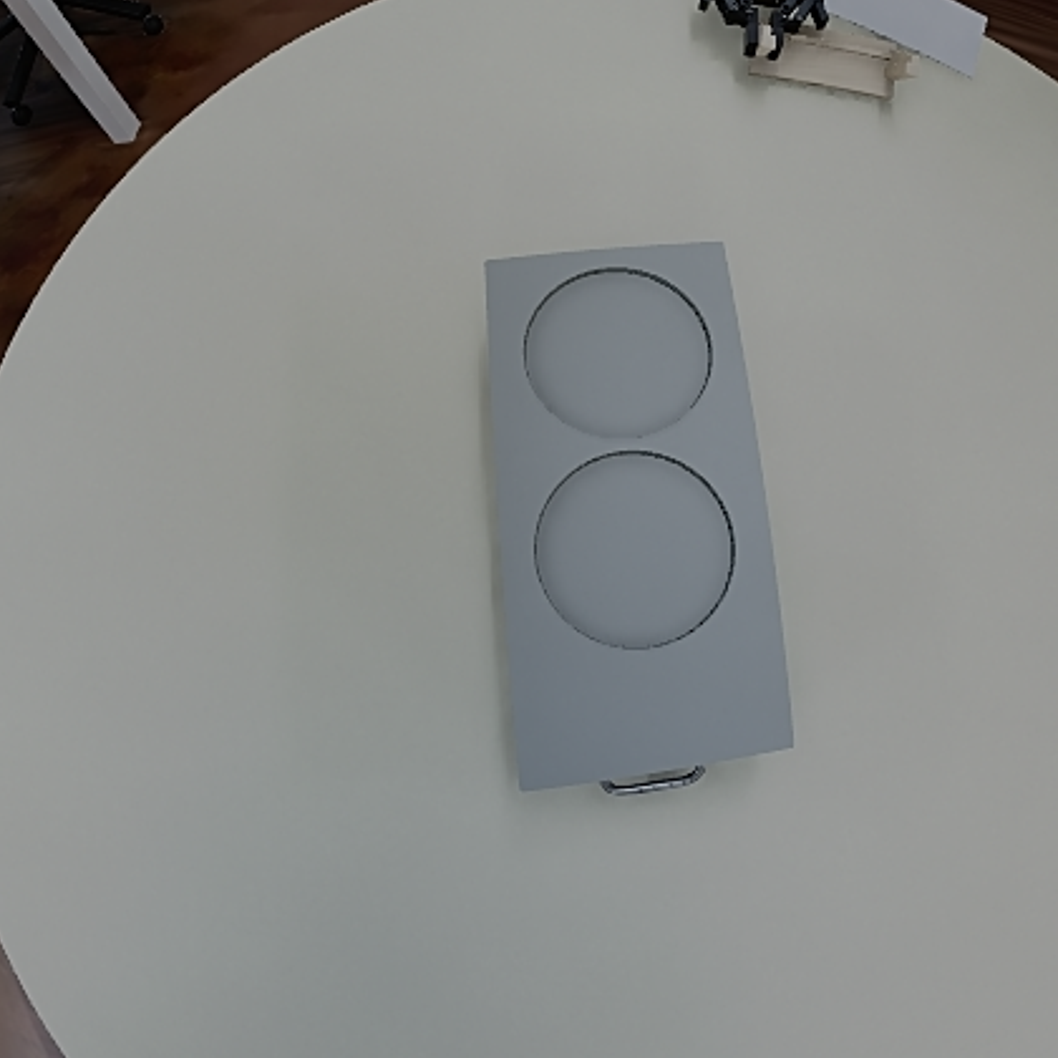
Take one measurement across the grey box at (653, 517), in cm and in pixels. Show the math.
Physical span ~ 12.1 cm
Edge pixels: (499, 532), (768, 507)
Apparent span = sqrt((768 - 499)**2 + (532 - 507)**2) = 270 px
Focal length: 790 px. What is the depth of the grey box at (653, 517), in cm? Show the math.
Depth = focal length * physical span / apparent span = 790 * 12.1 / 270 = 35.4 cm
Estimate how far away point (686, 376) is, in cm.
36.4
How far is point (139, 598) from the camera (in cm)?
40.9
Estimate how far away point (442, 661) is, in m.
0.40
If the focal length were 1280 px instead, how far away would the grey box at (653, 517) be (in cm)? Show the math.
Depth = focal length * physical span / apparent span = 1280 * 12.1 / 270 = 57.4 cm
